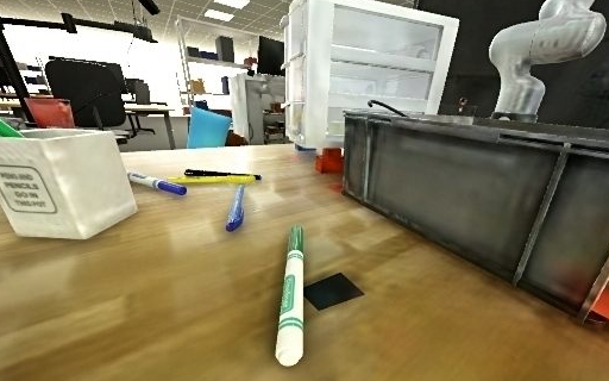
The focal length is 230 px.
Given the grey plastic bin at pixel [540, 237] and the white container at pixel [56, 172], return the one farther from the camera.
white container
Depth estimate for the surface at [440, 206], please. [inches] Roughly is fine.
9
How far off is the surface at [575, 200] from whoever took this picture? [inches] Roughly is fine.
5
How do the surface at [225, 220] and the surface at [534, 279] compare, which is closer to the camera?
surface at [534, 279]
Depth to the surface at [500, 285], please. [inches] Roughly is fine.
7
